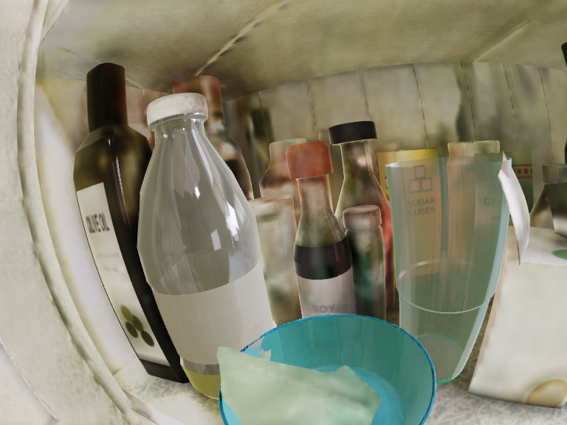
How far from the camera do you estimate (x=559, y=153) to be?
215 mm

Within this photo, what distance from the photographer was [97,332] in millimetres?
165

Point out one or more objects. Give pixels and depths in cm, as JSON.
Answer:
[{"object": "soy sauce bottle", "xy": [311, 159], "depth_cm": 16.4}, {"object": "small spice jar", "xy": [364, 246], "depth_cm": 17.8}, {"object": "clear bottle", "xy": [178, 251], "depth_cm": 12.1}, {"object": "teal tumbler", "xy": [446, 251], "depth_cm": 10.0}]

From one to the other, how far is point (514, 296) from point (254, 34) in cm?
26.6

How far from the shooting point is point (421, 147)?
0.307 meters

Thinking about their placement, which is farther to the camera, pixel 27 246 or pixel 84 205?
pixel 84 205

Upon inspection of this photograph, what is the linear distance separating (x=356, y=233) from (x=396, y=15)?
7.74 inches

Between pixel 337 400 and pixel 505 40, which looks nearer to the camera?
pixel 337 400

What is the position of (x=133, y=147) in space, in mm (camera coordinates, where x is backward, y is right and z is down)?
(-150, -105, -45)

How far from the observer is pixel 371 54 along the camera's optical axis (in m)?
0.252

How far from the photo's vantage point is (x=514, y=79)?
22.3 centimetres

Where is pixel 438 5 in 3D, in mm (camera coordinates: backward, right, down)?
(-129, 130, -174)

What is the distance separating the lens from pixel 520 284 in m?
0.079

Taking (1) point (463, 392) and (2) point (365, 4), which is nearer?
(1) point (463, 392)

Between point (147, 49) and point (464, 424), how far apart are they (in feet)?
1.181

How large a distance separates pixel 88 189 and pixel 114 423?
164 millimetres

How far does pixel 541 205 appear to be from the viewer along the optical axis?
11.5 centimetres

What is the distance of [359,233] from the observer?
0.584ft
